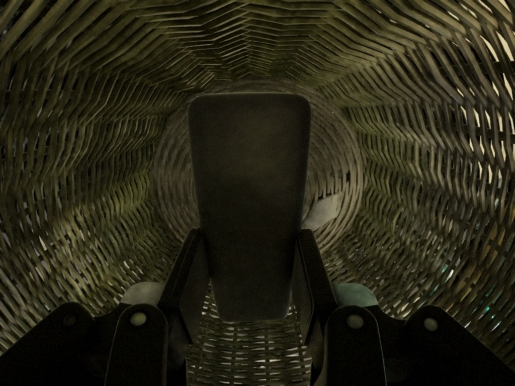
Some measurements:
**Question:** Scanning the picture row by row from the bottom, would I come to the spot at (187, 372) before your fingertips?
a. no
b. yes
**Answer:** b

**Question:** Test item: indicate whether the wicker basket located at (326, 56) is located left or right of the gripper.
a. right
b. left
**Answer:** a

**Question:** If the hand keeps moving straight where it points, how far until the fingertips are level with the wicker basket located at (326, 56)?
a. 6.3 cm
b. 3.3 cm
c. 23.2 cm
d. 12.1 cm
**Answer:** b

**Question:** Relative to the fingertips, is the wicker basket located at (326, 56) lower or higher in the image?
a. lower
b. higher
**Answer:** b

